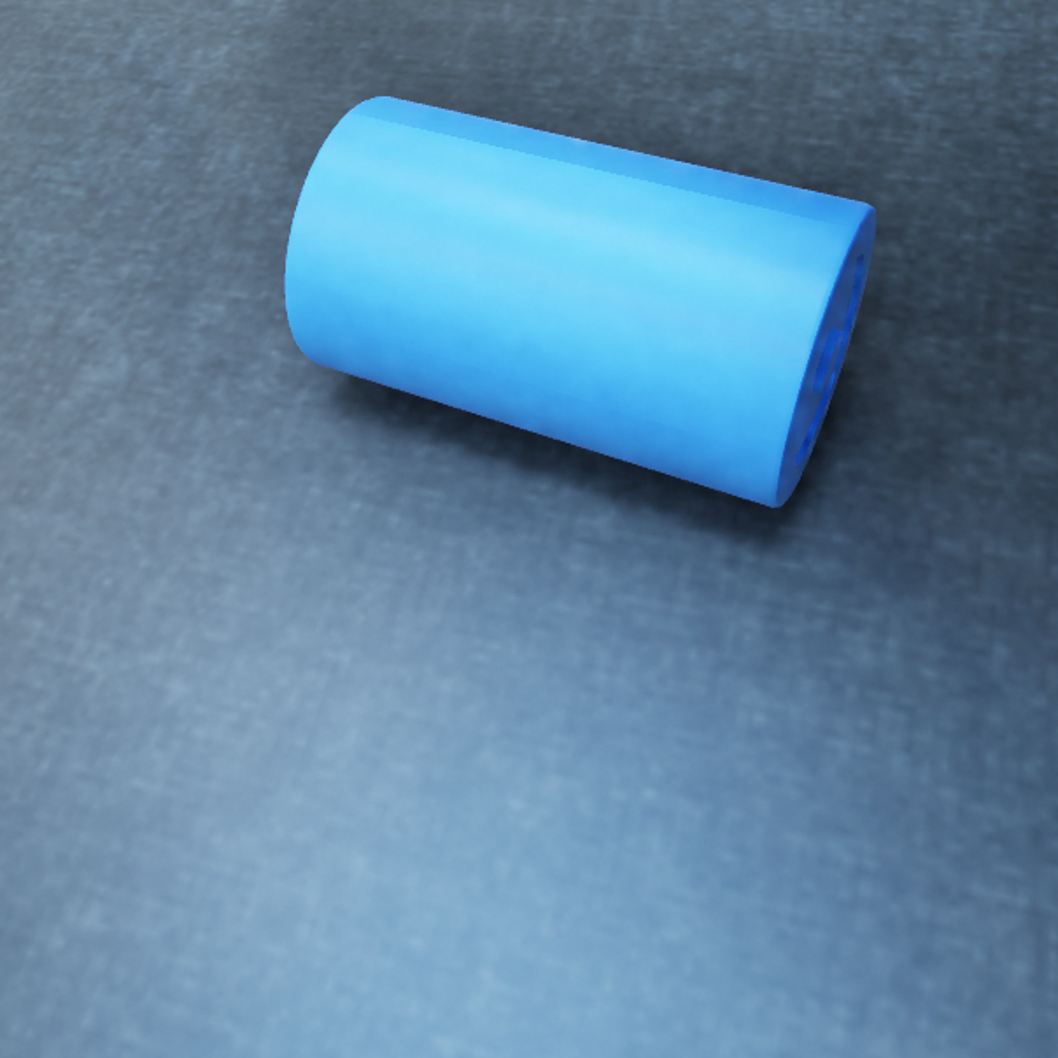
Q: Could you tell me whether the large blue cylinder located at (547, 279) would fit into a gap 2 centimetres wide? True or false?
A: false
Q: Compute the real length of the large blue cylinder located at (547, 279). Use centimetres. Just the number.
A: 6
